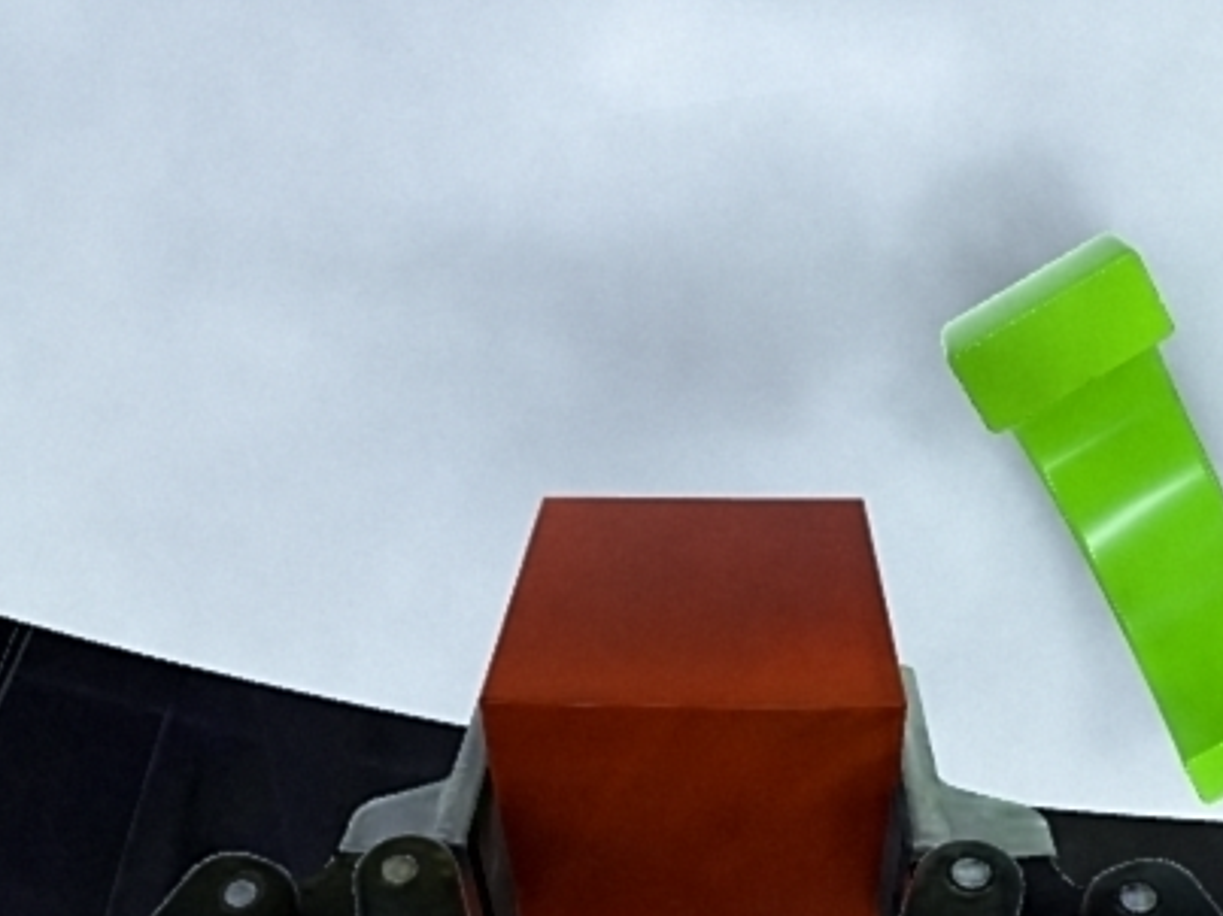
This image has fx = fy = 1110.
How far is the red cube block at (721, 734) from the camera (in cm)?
13.3
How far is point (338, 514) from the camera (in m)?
0.305
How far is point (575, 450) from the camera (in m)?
0.293
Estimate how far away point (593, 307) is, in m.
0.275
